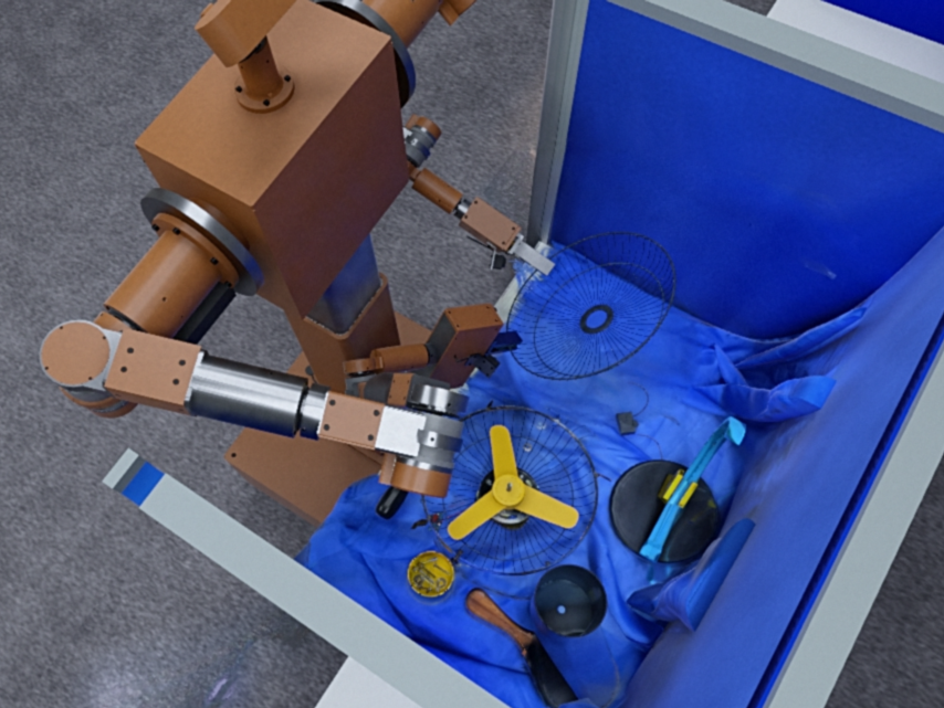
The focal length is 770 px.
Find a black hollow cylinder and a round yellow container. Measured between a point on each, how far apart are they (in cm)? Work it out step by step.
Black hollow cylinder: at (580, 606), depth ~ 124.0 cm
Round yellow container: at (441, 563), depth ~ 128.3 cm
Difference across the image ~ 23.2 cm
Depth difference = 128.3 - 124.0 = 4.3 cm
Total distance = sqrt(difference across the image**2 + depth difference**2) = sqrt(23.2**2 + 4.3**2) = 23.6 cm
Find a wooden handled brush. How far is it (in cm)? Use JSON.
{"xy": [560, 690], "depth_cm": 119.2}
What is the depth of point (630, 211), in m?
1.257
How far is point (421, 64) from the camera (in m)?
2.615
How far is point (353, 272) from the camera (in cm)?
116.9
